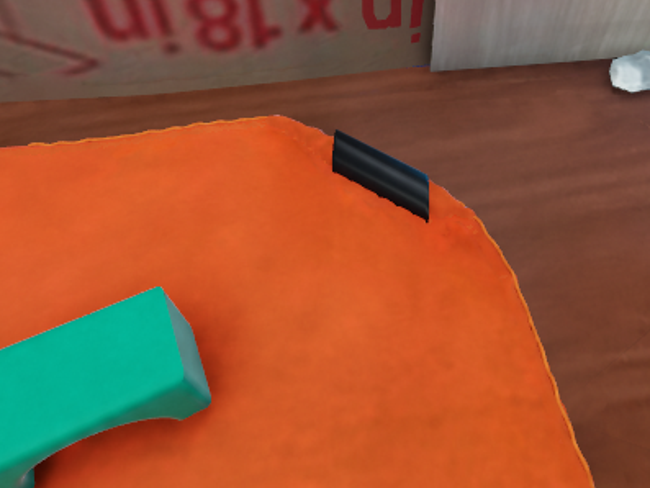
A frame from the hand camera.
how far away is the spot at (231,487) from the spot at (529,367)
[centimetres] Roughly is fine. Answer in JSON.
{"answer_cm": 10}
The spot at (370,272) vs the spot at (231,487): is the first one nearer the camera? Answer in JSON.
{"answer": false}
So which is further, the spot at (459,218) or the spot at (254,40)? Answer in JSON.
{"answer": "spot at (254,40)"}
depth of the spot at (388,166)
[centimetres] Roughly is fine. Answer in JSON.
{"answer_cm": 21}
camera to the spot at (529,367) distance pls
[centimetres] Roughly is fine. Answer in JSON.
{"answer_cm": 17}
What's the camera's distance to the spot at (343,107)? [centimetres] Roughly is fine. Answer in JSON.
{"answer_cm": 24}
